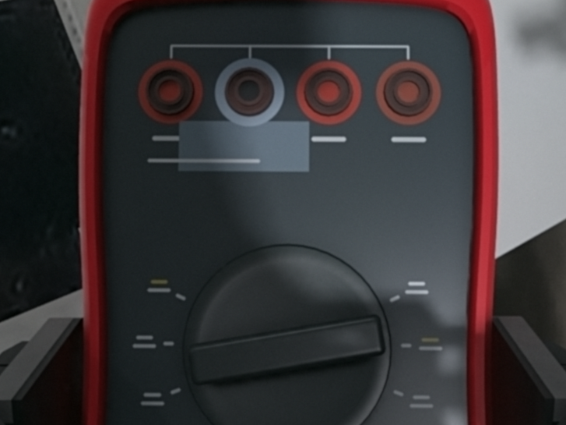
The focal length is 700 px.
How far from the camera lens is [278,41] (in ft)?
0.465

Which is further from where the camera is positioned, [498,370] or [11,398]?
[498,370]

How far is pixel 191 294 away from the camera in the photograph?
0.139m

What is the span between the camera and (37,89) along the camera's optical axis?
12.24 inches

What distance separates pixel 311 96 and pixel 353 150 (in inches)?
0.55

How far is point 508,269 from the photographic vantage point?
1.529m

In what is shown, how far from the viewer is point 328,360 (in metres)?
0.135

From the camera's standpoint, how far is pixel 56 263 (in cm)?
30.5

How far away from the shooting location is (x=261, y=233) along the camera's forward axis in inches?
5.48

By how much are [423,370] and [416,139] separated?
1.79 inches

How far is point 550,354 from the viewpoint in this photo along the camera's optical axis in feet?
0.412

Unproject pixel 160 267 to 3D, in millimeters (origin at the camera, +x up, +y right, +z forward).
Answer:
(-11, -24, 139)

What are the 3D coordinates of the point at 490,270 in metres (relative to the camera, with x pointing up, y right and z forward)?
(-0.011, 0.040, 0.136)

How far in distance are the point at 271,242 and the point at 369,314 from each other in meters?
0.024

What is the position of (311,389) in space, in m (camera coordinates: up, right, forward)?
(-0.034, 0.006, 0.137)

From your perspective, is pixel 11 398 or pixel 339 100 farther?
pixel 339 100

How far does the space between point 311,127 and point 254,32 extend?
23 mm

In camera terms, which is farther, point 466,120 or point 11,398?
point 466,120

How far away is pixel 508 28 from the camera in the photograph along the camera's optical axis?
1.575ft

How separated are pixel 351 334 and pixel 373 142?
0.038 metres

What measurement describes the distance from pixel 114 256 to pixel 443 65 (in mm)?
76
